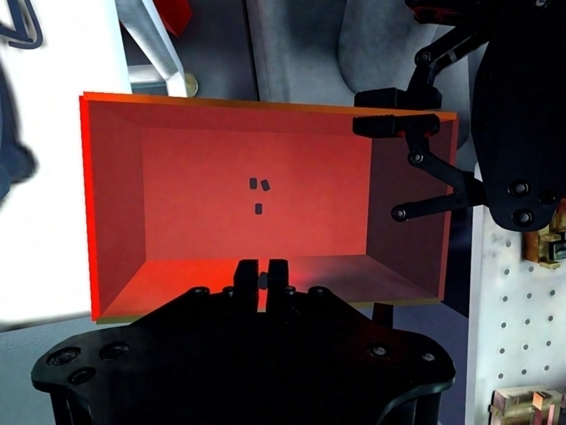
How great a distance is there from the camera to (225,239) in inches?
8.65

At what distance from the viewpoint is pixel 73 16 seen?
0.230 meters

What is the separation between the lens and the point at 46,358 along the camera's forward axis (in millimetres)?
72

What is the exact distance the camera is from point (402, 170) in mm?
191

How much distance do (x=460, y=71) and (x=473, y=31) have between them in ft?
2.474

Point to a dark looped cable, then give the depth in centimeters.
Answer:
[7, 32], 21.8 centimeters

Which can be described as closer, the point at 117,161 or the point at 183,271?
the point at 117,161

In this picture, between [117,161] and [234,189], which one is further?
[234,189]

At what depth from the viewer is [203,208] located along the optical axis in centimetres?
21.4

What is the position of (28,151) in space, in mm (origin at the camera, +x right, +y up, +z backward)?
(-183, 43, -235)

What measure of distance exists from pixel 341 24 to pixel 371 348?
0.749m

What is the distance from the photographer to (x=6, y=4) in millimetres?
222

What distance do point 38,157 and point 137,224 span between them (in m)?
0.114

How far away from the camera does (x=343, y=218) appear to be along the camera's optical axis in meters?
0.233

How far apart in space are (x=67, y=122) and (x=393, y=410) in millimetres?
269

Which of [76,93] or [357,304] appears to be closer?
[357,304]

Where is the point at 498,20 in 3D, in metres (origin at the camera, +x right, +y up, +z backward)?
(0.074, 0.066, -0.112)

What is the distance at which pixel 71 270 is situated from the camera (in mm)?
251
